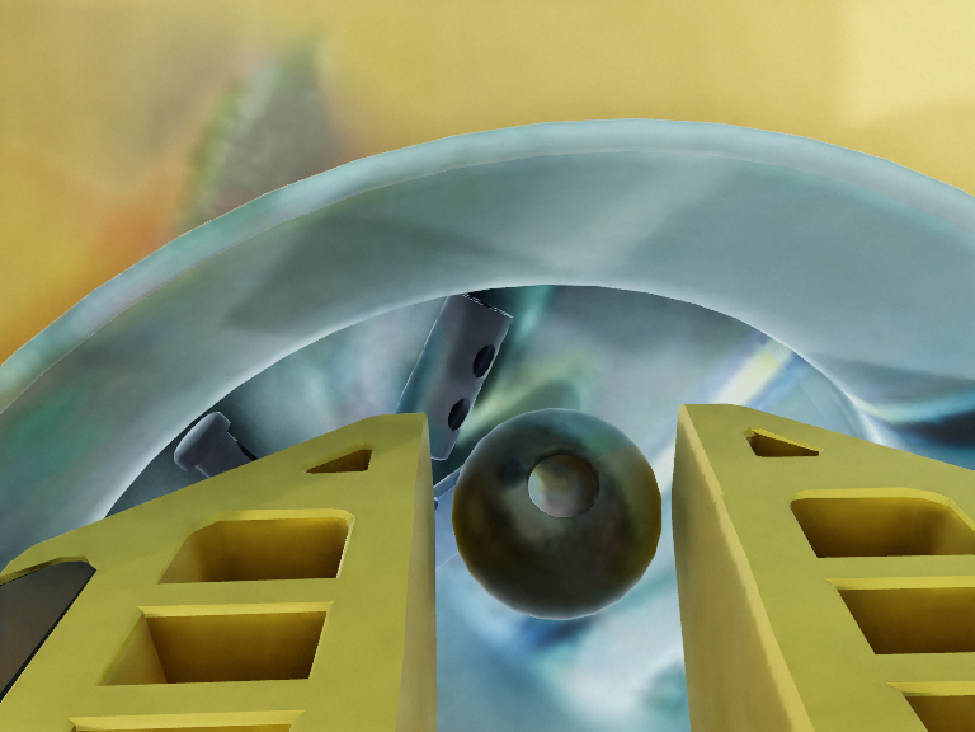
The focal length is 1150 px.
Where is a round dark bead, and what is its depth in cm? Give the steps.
Position in the image: (580, 536)
Endpoints: (556, 408), (556, 619)
Size in pixels = 619 − 408 = 211 px
True size ≈ 1.8 cm
Distance = focal length × true size / size in pixels = 1150 × 1.8 / 211 = 9.8 cm
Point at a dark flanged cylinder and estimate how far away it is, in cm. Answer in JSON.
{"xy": [194, 449], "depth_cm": 12.5}
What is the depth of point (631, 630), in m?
0.148
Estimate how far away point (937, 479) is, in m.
0.080
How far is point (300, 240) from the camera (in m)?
0.082
